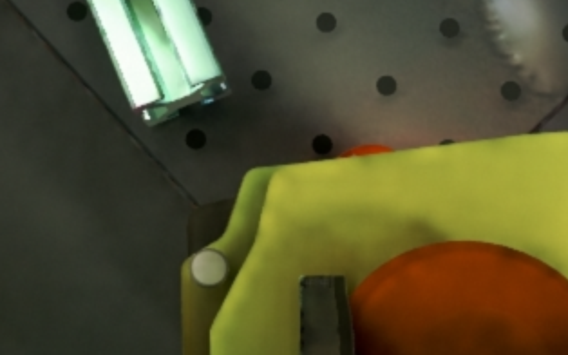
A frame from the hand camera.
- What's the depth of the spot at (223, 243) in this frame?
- approximately 0.201m
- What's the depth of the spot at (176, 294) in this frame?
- approximately 0.318m
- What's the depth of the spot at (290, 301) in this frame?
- approximately 0.186m
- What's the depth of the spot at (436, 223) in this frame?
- approximately 0.190m
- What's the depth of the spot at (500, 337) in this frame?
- approximately 0.155m
